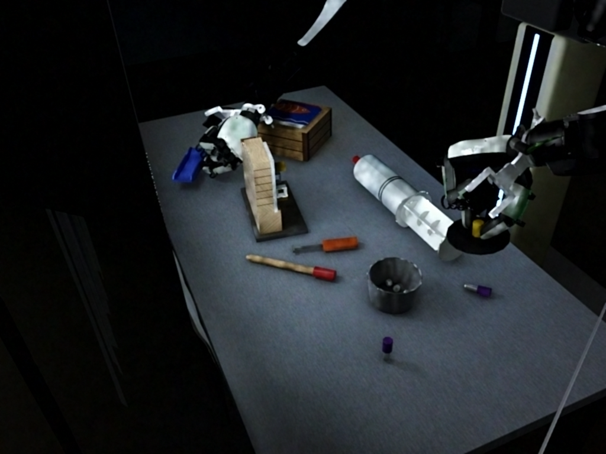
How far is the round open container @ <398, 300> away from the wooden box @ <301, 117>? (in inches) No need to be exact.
Roughly 24 inches
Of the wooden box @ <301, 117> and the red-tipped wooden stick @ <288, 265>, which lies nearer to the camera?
The red-tipped wooden stick
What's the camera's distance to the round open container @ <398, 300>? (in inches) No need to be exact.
Roughly 35 inches
